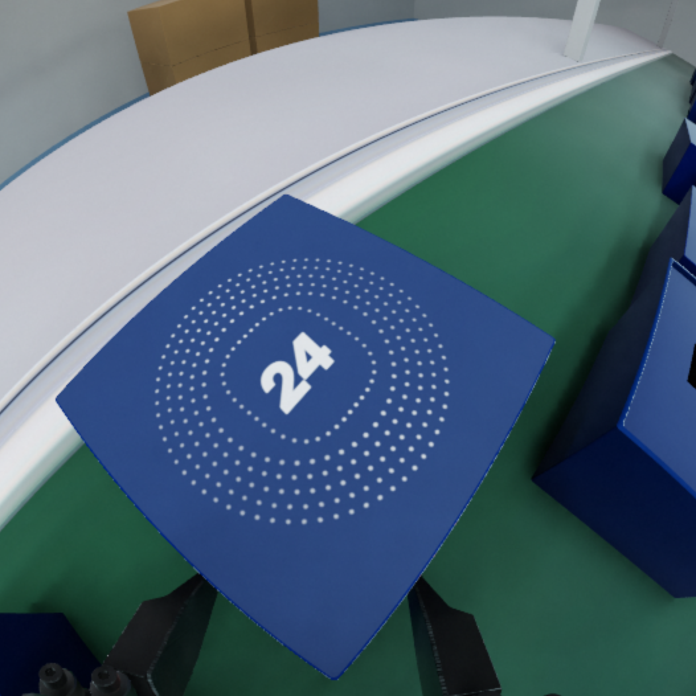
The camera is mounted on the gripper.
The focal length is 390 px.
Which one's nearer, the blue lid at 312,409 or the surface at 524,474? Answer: the blue lid at 312,409
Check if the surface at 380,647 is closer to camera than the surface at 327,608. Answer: no
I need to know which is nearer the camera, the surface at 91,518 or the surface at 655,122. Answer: the surface at 91,518
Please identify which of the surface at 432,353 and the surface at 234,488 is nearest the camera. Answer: the surface at 234,488
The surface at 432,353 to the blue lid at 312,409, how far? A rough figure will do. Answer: about 4 cm
